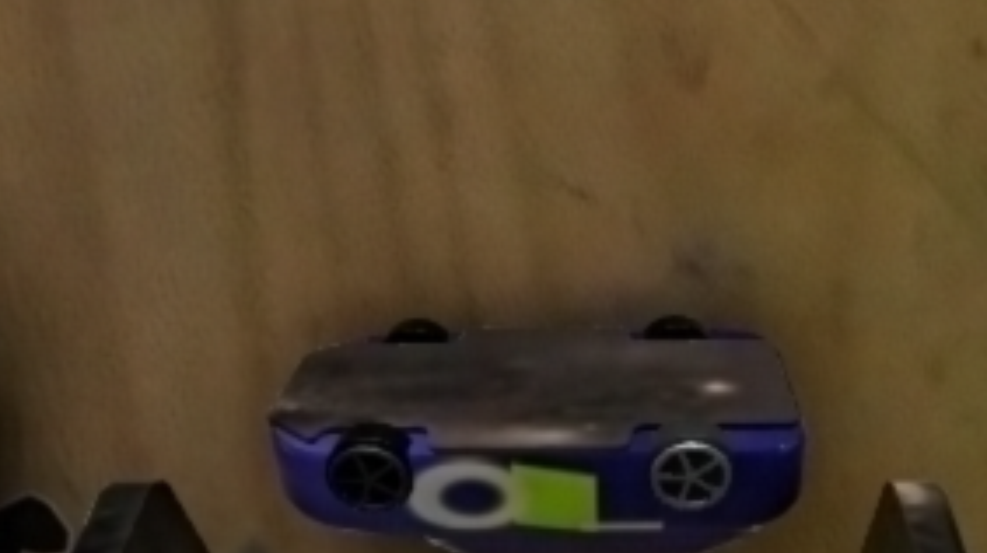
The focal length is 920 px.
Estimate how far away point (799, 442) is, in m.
0.111
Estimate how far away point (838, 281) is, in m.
0.140
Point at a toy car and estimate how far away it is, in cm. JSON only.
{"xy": [467, 425], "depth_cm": 11.3}
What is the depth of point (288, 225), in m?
0.140
